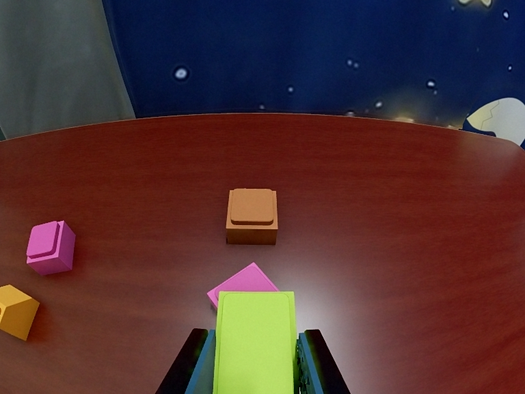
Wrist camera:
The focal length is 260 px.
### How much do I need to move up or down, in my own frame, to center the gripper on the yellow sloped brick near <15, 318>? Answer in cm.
2 cm down.

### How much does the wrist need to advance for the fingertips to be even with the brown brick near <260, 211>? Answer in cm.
Approx. 7 cm.

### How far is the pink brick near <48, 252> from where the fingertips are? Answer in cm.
Approx. 15 cm.

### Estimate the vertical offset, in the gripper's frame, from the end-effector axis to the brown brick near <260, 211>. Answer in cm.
5 cm up.

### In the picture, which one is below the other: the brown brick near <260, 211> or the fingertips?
The fingertips.

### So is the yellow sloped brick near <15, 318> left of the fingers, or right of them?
Left.

